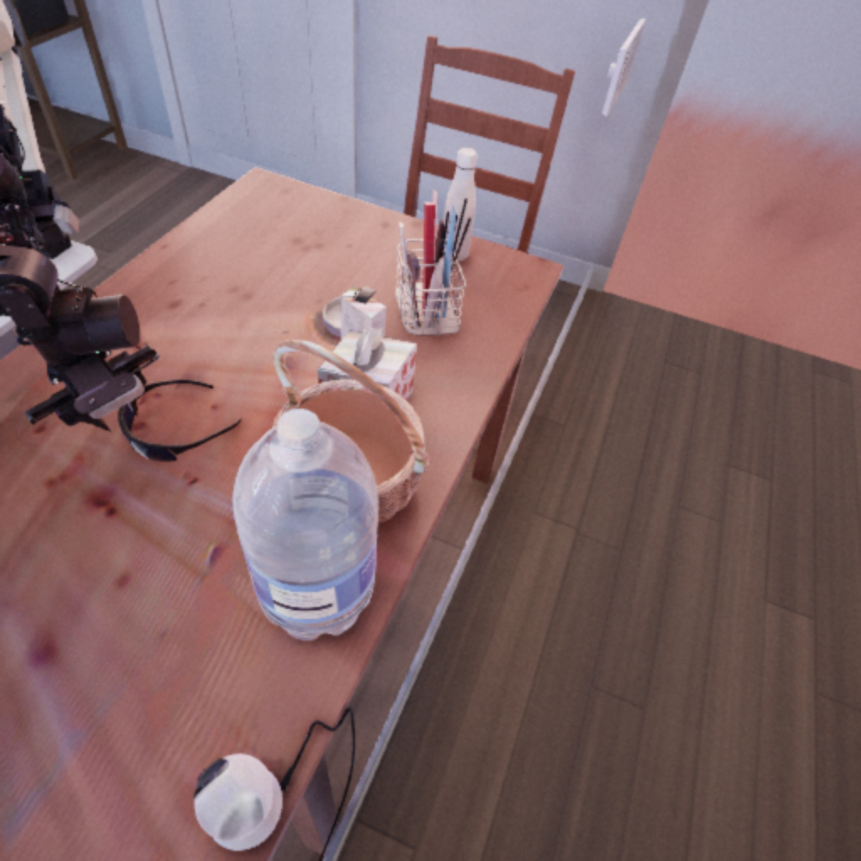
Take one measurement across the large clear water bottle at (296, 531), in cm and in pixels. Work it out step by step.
True span ≈ 14.0 cm
Edges: (237, 531), (376, 531)
Apparent span = 376 - 237 = 139 px
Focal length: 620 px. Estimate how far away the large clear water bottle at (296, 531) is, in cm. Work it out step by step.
Distance from the camera = focal length · true span / apparent span = 620 · 14.0 / 139 = 62.4 cm
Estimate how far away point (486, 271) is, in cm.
129.3
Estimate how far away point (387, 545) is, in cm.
86.6
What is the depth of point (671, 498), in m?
1.883
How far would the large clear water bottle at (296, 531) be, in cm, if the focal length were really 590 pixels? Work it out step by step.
Distance from the camera = focal length · true span / apparent span = 590 · 14.0 / 139 = 59.4 cm
